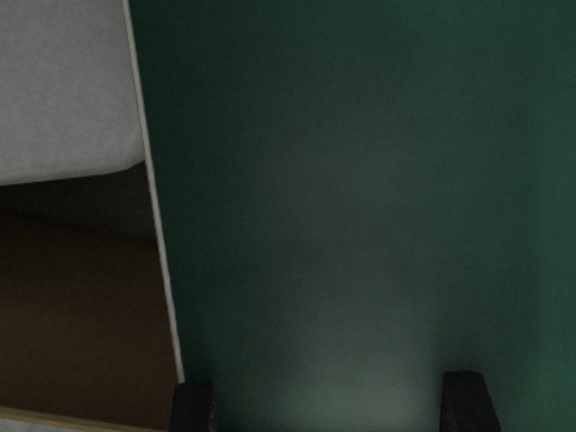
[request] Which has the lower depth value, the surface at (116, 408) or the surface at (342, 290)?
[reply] The surface at (342, 290).
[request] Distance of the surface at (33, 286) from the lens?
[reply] 779 millimeters.
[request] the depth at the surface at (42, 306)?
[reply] 744 millimeters.
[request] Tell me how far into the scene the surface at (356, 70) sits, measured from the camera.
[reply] 166 millimeters.
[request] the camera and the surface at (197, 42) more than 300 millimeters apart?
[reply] No.
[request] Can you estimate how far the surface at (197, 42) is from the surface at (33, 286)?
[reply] 655 millimeters.
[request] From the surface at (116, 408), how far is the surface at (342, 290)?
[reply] 460 millimeters.
